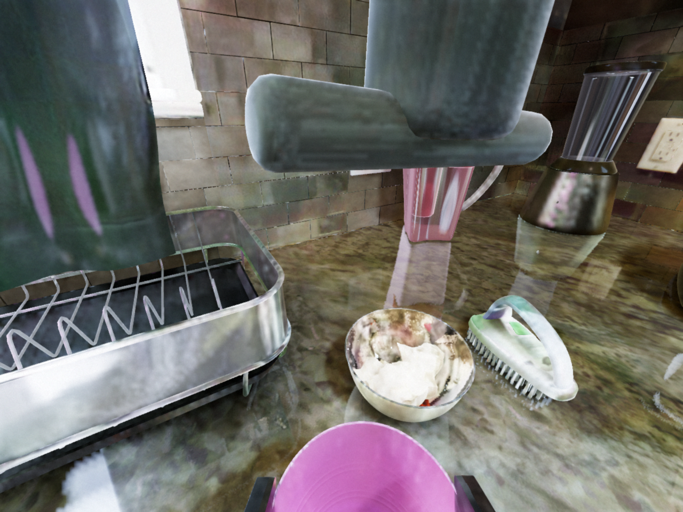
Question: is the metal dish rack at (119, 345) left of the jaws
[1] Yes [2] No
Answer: 1

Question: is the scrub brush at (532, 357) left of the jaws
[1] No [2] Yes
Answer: 1

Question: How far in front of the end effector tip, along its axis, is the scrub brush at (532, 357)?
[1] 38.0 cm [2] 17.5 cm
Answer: 2

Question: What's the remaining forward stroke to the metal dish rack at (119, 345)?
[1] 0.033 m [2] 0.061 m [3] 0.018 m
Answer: 2

